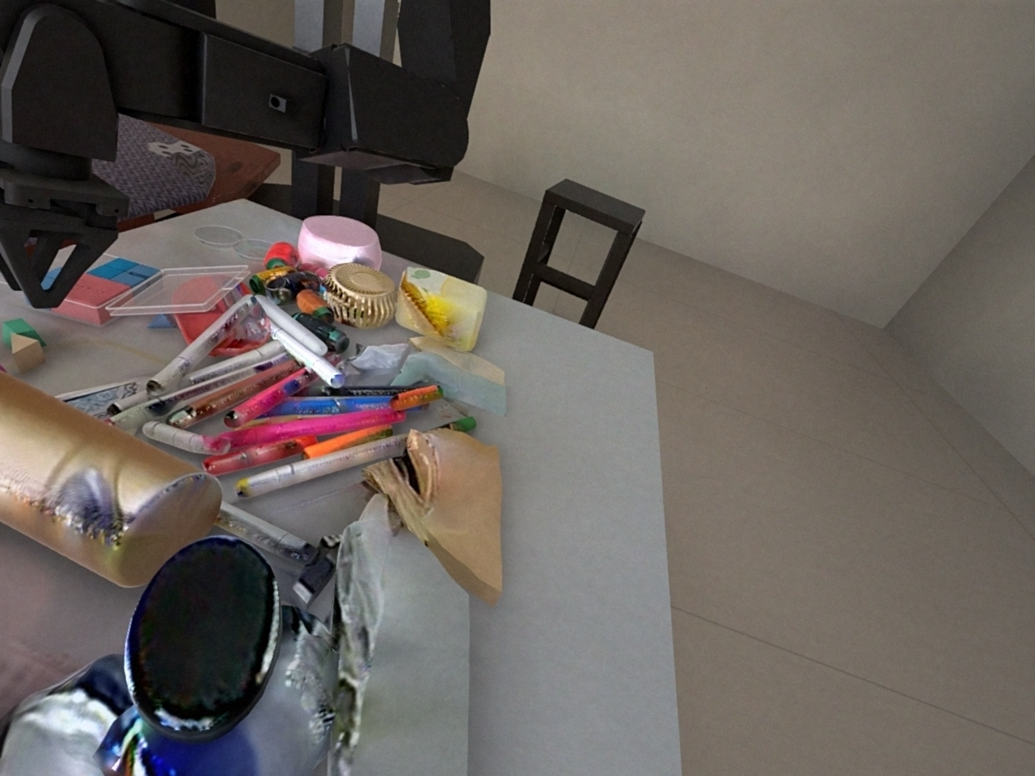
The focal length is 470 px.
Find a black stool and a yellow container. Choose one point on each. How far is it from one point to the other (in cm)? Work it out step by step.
Black stool: pixel (568, 196), depth ≈ 107.4 cm
Yellow container: pixel (424, 303), depth ≈ 51.1 cm
Difference in the image plane ≈ 41.2 cm
Depth difference = 107.4 - 51.1 = 56.3 cm
Distance = √(difference in the image plane² + depth difference²) = √(41.2² + 56.3²) = 69.8 cm
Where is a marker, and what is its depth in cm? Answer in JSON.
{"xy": [317, 344], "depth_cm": 41.7}
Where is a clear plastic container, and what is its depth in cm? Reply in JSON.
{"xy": [188, 288], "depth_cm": 43.4}
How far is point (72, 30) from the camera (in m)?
0.275
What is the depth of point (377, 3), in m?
0.726
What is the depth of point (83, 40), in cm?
28.1
